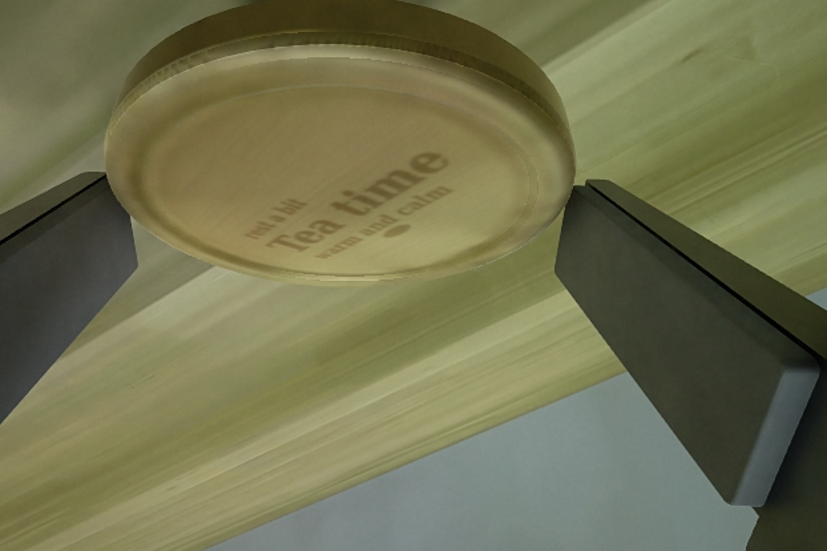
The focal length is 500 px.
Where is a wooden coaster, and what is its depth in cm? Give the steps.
Position in the image: (341, 133)
Edges: (104, 141), (572, 141)
Apparent span = 572 - 104 = 468 px
True span ≈ 6.4 cm
Depth = focal length × true span / apparent span = 500 × 6.4 / 468 = 6.8 cm
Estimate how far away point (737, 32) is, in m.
0.177
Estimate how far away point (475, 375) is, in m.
0.321
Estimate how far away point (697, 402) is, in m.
0.053
